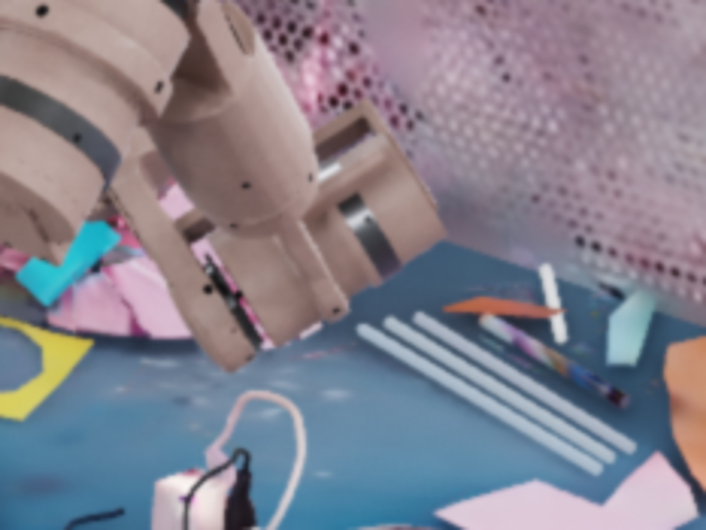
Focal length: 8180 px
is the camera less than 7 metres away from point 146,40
yes
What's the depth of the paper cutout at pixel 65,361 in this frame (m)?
approx. 4.68 metres
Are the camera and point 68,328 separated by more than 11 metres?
no
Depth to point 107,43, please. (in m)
approx. 3.91 metres
